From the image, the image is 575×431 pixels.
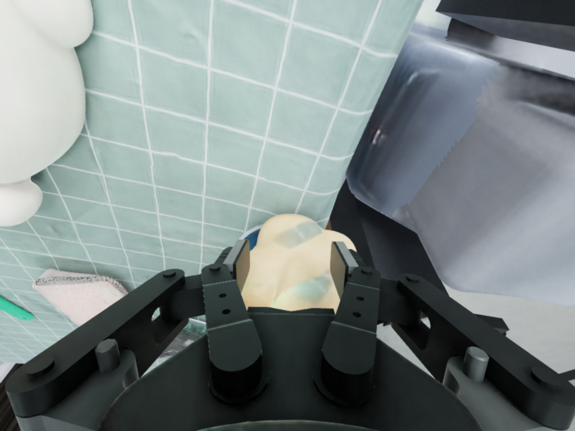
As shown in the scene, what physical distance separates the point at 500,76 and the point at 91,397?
436 mm

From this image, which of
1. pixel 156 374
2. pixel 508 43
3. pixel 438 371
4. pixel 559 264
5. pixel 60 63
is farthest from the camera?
pixel 508 43

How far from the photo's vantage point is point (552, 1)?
0.774ft

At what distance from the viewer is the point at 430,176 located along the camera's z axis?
364 millimetres

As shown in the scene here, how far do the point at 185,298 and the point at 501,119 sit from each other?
0.36 meters

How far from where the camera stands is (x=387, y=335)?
0.39 m

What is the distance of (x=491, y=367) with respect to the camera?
0.215 ft

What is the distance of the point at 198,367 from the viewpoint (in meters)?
0.06

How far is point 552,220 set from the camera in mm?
220

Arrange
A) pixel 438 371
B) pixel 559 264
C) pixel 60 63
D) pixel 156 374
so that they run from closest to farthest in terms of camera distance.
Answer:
pixel 156 374 → pixel 438 371 → pixel 60 63 → pixel 559 264

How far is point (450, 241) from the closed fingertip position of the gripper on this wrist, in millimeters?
258

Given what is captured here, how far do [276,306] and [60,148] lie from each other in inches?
8.24

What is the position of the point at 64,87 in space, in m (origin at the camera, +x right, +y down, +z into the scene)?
(-0.148, -0.086, 0.161)

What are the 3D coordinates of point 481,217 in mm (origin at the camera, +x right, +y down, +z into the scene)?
(218, 2, 271)

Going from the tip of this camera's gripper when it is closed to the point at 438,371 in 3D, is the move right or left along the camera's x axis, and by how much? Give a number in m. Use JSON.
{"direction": "right", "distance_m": 0.051}

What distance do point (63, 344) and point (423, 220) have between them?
0.40 meters

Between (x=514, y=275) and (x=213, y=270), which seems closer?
(x=213, y=270)

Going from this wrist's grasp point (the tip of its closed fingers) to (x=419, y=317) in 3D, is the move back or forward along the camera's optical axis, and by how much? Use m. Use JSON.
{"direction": "back", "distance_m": 0.050}

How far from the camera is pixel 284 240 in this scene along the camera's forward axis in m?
0.21

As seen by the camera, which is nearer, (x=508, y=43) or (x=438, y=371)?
(x=438, y=371)

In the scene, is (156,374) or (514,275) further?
(514,275)

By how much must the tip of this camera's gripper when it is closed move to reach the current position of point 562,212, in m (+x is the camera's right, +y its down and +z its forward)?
(0.243, -0.028, 0.061)

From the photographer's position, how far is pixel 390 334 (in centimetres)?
38.8

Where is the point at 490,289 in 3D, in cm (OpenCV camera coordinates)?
(24.8, 9.0, 29.4)

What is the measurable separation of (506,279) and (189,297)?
1.138 feet

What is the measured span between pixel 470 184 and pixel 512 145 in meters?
0.06

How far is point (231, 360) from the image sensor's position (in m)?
0.05
